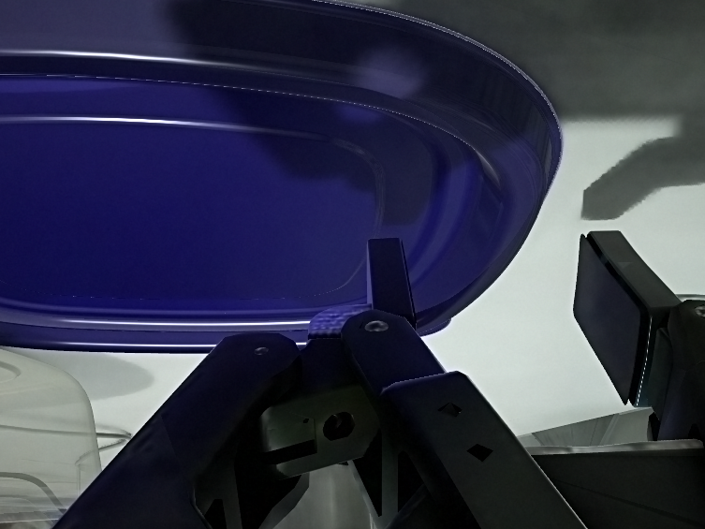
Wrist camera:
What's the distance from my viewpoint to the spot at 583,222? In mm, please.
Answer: Estimated at 186mm.
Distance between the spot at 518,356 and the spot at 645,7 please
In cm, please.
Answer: Around 21.8cm.
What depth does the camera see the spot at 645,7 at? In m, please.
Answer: It's roughly 0.113m from the lens.
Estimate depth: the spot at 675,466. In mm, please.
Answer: Roughly 94mm from the viewpoint.
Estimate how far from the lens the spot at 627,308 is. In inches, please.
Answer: Looks like 5.4in.
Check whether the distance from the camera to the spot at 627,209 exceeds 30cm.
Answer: no
